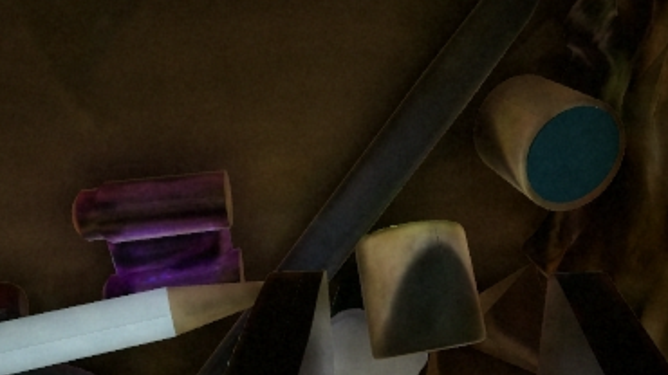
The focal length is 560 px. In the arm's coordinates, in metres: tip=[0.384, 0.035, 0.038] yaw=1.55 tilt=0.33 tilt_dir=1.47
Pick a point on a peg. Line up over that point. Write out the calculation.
Peg: at (434, 305)
Going straight down, the gripper lands at: (417, 301)
Error right in the picture ≈ 0.002 m
Error up in the picture ≈ 0.000 m
Picture right, in the arm's axes = (cos(yaw), sin(yaw)) = (cos(1.55), sin(1.55)) = (0.021, 1.000)
Picture up, in the arm's axes = (-sin(yaw), cos(yaw)) = (-1.000, 0.021)
Move = error right × picture right + error up × picture up = 0.002 × (0.021, 1.000) + 0.000 × (-1.000, 0.021) = (0.000, 0.002) m
New position = tip + move = (0.384, 0.035) + (0.000, 0.002) = (0.384, 0.037) m
Distance to move = √(0.000² + 0.002²) = 0.002 m
Lined up already (within 0.02 m)? 0.002 < 0.02, so yes
